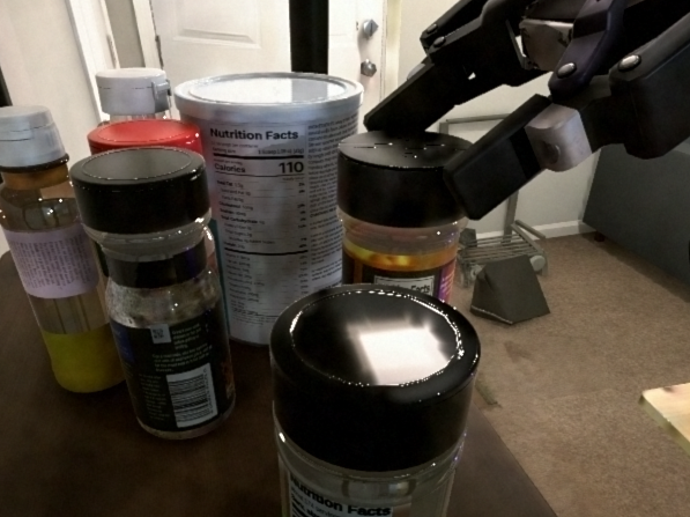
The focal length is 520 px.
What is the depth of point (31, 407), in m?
0.284
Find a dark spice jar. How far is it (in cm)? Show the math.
Pixel: (169, 386)
Opposite edges: (113, 334), (225, 318)
Size in pixels = √((225 - 113)² + (334 - 318)²) = 113 px
Physical size ≈ 4.9 cm
Depth = focal length · physical size / size in pixels = 520 · 4.9 / 113 = 22.5 cm
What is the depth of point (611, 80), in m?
0.142
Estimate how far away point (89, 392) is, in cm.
29.4
